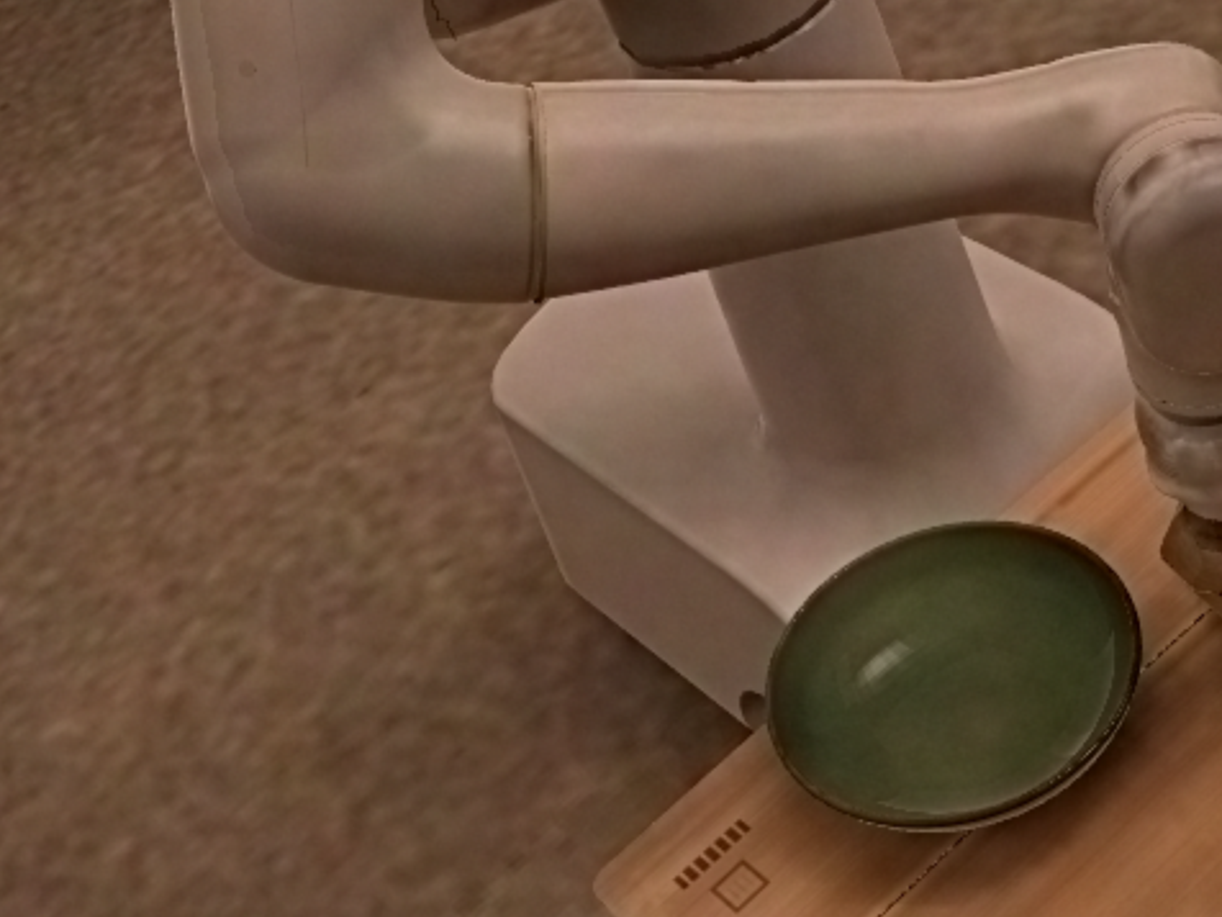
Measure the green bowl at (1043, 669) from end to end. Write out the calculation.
Physical size: about 20.2 cm
Endpoints: (767, 676), (1139, 676)
Size in the image = 1139 - 767 = 372 px
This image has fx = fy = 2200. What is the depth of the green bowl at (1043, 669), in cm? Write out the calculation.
Depth = focal length * physical size / size in the image = 2200 * 20.2 / 372 = 119.5 cm
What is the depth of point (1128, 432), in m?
1.290
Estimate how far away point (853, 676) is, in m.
1.212
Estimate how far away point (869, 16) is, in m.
1.341
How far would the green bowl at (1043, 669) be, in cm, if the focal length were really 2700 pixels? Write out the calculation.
Depth = focal length * physical size / size in the image = 2700 * 20.2 / 372 = 146.6 cm
